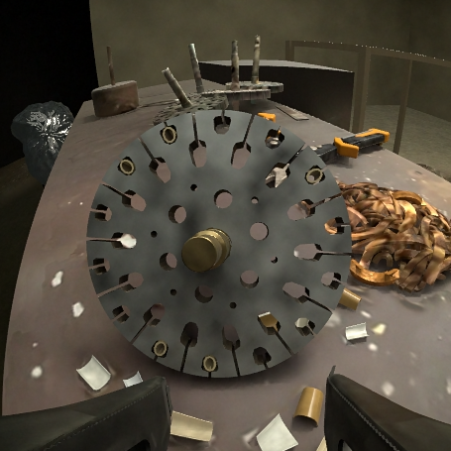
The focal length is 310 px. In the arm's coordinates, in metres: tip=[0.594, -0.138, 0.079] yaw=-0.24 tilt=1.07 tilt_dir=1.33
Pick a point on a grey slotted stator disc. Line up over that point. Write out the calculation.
Grey slotted stator disc: at (224, 249)
Spot straight below the gripper: (256, 450)
Gap right in the picture ≈ -0.011 m
Gap up in the picture ≈ 0.055 m
Picture right, in the arm's axes = (cos(yaw), sin(yaw)) = (cos(-0.24), sin(-0.24)) = (0.971, -0.238)
Picture up, in the arm's axes = (-sin(yaw), cos(yaw)) = (0.238, 0.971)
Move = gap right × picture right + gap up × picture up = -0.011 × (0.971, -0.238) + 0.055 × (0.238, 0.971) = (0.002, 0.056) m
New position = tip + move = (0.594, -0.138) + (0.002, 0.056) = (0.596, -0.082) m
Length of the move = √(0.002² + 0.056²) = 0.056 m
Lined up before moving (within 0.02 m)? 0.056 ≥ 0.02, so no
